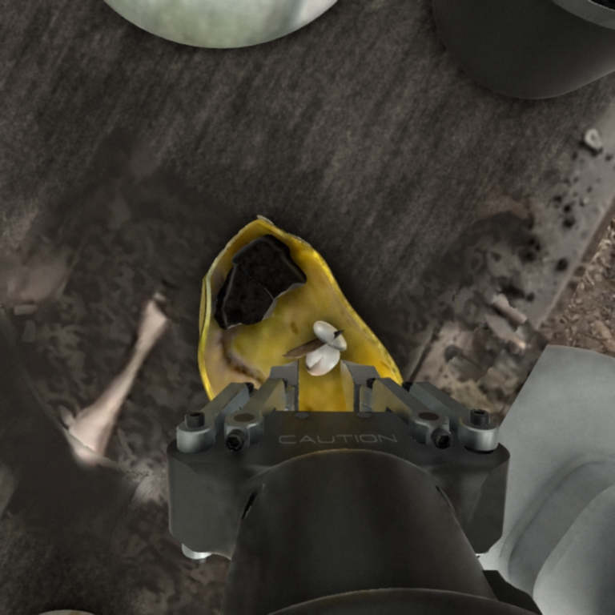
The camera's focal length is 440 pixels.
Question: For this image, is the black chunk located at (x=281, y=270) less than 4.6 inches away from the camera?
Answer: nope

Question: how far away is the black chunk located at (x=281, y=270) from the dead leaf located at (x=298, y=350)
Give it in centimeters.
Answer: roughly 4.5 centimeters

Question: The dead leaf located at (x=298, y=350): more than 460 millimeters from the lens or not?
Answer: nope

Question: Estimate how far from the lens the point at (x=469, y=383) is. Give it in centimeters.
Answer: roughly 24.2 centimeters

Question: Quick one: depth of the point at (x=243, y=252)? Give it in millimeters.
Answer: roughly 222 millimeters

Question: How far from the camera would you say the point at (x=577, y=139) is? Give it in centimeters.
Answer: roughly 23.9 centimeters

